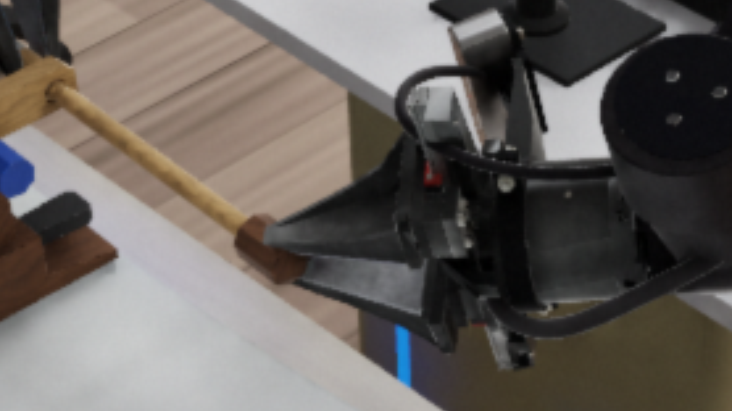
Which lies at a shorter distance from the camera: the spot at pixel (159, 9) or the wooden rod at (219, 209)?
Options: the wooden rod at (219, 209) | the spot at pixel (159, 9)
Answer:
the wooden rod at (219, 209)
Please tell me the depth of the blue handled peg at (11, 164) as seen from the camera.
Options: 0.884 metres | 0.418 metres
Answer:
0.884 metres
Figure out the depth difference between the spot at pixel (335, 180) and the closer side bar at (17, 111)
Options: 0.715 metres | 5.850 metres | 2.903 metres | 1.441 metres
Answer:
1.441 metres
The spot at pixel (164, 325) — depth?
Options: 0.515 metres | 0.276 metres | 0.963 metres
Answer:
0.963 metres
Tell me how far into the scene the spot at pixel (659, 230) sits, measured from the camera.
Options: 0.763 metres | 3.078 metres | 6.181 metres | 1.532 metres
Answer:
0.763 metres
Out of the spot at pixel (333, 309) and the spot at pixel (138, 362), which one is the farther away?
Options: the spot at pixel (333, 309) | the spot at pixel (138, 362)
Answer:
the spot at pixel (333, 309)
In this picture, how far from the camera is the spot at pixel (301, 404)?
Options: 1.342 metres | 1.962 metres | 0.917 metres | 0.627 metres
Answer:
0.917 metres
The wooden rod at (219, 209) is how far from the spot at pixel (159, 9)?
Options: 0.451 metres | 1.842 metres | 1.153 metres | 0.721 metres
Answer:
1.842 metres
